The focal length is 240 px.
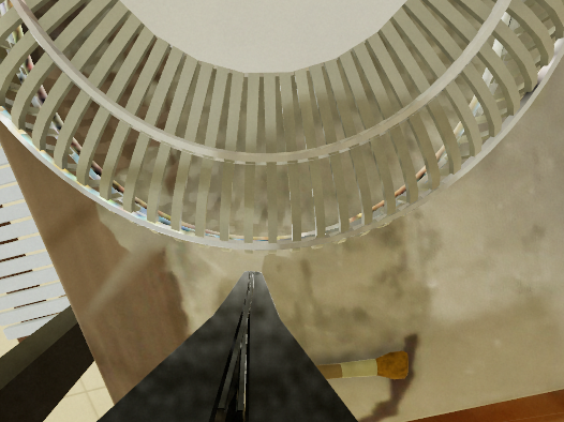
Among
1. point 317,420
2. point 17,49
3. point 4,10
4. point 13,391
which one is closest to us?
point 317,420

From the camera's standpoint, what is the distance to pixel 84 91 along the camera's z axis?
59 millimetres

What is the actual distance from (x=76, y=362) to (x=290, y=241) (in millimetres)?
250

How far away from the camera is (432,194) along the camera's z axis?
0.081m

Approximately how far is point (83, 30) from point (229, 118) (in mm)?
40

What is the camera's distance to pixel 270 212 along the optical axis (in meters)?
0.072

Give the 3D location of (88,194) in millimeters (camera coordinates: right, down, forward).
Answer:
(-60, -5, 72)

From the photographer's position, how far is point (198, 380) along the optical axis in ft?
0.135

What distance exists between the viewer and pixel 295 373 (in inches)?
1.76

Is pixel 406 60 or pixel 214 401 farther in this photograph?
pixel 406 60

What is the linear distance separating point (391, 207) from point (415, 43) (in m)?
0.044

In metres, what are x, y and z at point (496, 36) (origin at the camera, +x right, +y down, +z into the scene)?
(0.055, -0.045, 0.066)

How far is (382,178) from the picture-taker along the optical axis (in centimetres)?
7.2

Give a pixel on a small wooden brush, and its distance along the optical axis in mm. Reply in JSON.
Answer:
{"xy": [398, 361], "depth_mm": 135}

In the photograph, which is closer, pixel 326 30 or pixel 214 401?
pixel 214 401

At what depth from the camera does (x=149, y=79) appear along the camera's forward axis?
5.8 centimetres

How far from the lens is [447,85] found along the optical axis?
6.6 cm
